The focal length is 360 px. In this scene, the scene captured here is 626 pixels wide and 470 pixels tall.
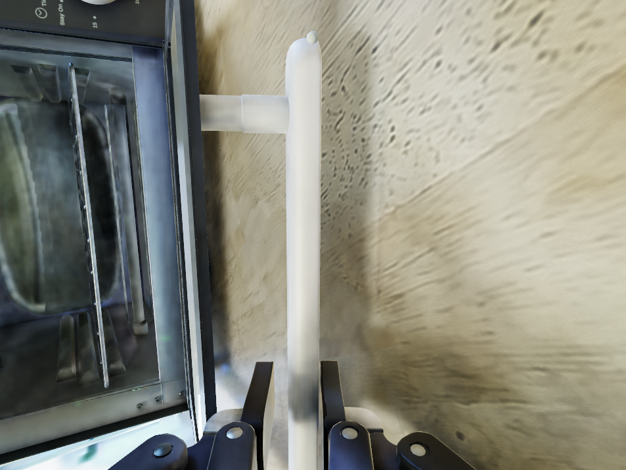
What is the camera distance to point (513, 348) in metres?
0.096

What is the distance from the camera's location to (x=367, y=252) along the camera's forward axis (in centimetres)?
13.9

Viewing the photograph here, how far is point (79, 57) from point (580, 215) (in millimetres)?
289

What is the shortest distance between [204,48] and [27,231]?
1.053ft

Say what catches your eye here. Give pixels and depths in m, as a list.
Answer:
- wire rack (96, 313): 0.304 m

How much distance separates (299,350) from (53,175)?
1.417ft

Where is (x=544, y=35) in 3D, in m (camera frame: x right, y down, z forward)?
(0.052, -0.045, 0.081)

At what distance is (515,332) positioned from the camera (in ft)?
0.311

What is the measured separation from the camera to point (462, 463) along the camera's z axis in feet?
0.310

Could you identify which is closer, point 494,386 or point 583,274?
point 583,274

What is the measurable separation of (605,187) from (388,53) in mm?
76

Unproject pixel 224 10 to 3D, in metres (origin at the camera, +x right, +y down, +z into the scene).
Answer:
(-0.057, -0.144, 0.227)

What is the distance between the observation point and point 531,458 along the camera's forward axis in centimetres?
9.5

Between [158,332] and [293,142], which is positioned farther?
[158,332]

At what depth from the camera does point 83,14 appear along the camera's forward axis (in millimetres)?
225

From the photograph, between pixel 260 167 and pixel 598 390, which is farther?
pixel 260 167

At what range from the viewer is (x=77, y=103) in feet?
0.776

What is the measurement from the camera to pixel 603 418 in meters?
0.080
